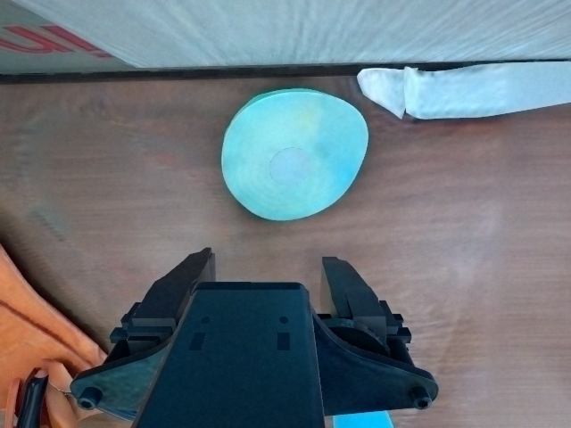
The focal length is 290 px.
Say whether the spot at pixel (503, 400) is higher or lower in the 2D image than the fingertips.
Lower.
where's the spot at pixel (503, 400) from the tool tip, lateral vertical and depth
16.9 centimeters right, 13.1 centimeters down, 2.4 centimeters forward.
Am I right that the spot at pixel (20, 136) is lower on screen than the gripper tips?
No.
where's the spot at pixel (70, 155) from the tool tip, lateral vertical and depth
10.2 centimeters left, 4.9 centimeters up, 2.9 centimeters forward.
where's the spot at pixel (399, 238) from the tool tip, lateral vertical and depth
7.3 centimeters right, 0.2 centimeters up, 2.7 centimeters forward.
